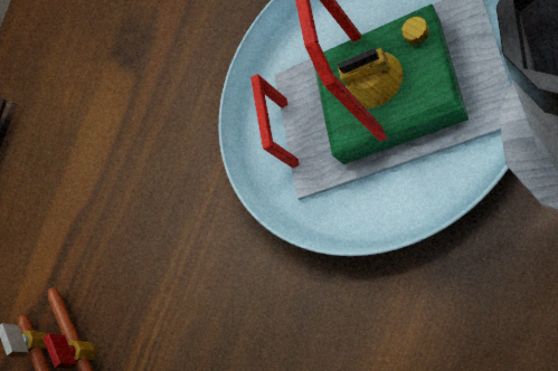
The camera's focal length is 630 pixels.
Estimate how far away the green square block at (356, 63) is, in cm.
33.7
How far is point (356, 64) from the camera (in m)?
0.319
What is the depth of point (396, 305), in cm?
33.5
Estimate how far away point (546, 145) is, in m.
0.188
